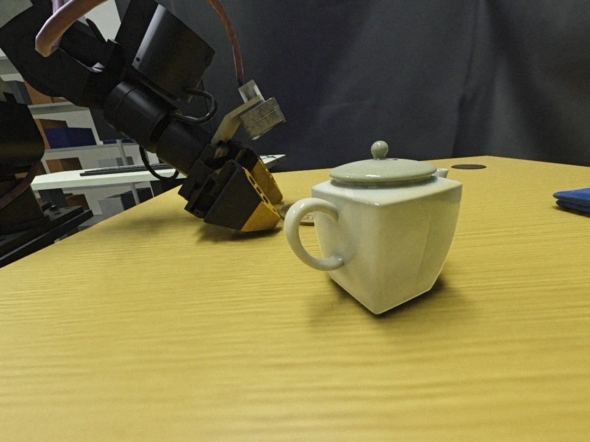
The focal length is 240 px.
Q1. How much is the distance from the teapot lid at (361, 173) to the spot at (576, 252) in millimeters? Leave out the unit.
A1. 182

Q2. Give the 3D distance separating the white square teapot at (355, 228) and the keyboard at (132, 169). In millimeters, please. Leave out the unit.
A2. 1087

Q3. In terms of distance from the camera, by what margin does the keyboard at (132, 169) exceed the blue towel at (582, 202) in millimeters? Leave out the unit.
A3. 722

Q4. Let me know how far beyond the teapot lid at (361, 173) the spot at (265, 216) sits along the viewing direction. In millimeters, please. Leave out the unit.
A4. 124

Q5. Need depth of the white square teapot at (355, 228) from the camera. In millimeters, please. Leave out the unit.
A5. 107

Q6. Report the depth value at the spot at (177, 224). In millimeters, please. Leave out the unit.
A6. 294

